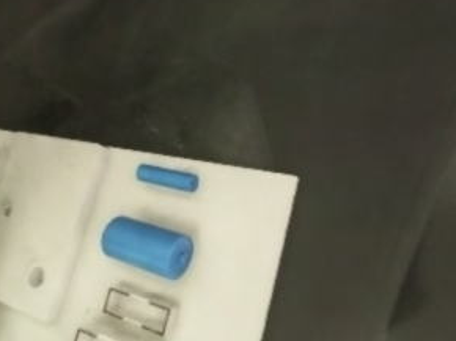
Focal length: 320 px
Query: Looking at the large blue cylinder @ (131, 245), how wide is it?
A: 0.02 m
B: 0.01 m
C: 0.03 m
Result: C
Query: how long the large blue cylinder @ (131, 245) is?
A: 0.14 m
B: 0.06 m
C: 0.10 m
Result: B
